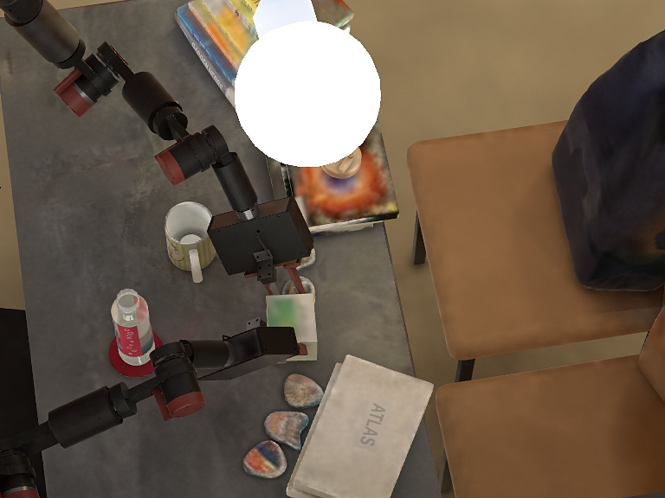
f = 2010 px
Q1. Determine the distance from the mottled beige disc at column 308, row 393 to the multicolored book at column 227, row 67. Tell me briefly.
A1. Approximately 60 centimeters.

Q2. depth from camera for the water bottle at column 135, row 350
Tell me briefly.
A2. Roughly 314 centimeters.

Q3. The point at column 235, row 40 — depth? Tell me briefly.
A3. Somewhere near 340 centimeters.

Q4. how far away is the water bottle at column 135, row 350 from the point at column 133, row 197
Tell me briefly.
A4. ~32 centimeters

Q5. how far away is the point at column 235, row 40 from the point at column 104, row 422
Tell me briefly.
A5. Roughly 82 centimeters.

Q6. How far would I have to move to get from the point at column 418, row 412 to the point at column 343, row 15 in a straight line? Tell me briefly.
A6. Straight line: 72 centimeters.

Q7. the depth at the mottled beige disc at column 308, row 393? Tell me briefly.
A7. 317 centimeters from the camera.

